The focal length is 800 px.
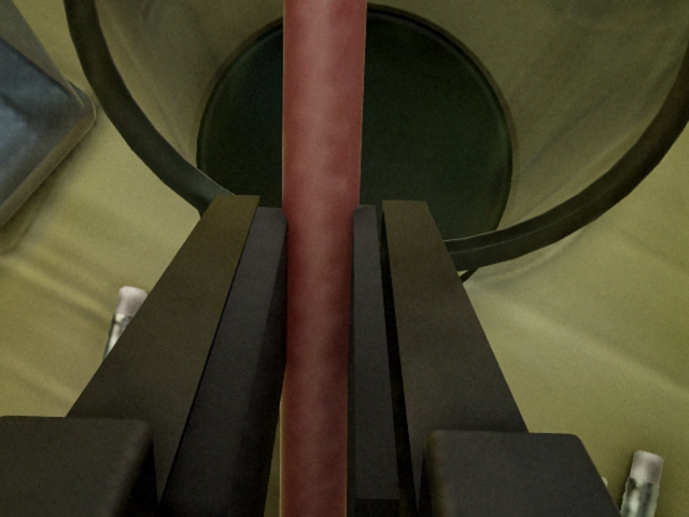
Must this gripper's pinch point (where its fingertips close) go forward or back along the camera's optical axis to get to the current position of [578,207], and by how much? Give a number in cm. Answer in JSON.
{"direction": "forward", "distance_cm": 2.5}

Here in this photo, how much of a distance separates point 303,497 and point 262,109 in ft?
0.460

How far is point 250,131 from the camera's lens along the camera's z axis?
0.665 ft

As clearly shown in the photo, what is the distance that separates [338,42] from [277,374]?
0.028m

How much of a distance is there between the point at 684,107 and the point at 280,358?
2.72 inches

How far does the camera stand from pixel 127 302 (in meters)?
0.189

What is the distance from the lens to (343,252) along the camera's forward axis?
0.236 ft

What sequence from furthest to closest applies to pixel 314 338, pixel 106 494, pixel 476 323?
pixel 314 338 > pixel 476 323 > pixel 106 494

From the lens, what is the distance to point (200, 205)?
0.100 metres

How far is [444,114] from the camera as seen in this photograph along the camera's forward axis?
20.6cm

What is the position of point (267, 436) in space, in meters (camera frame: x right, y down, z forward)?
(-0.006, 0.013, 0.057)

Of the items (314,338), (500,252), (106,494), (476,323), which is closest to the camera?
(106,494)

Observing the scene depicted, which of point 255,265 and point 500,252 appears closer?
point 255,265

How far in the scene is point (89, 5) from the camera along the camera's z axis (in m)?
0.104

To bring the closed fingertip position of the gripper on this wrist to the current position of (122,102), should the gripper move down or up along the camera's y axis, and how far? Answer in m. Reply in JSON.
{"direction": "up", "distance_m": 0.022}

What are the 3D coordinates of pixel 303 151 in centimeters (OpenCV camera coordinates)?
(-0.4, -0.9, 6.9)

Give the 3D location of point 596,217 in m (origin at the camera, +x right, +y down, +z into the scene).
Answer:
(0.033, -0.005, 0.103)

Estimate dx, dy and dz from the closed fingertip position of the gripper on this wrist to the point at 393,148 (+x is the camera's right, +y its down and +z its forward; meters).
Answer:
(0.015, -0.030, 0.126)

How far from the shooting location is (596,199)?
0.336 feet

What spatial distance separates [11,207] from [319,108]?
0.149 meters

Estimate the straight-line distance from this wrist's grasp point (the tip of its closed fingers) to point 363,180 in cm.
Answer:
12.6

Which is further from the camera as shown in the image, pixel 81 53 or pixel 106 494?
pixel 81 53

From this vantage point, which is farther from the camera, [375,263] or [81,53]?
[81,53]

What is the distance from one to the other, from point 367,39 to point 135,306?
0.091 m

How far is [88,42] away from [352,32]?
51 millimetres

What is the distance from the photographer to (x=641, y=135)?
106mm

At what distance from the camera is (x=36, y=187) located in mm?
198
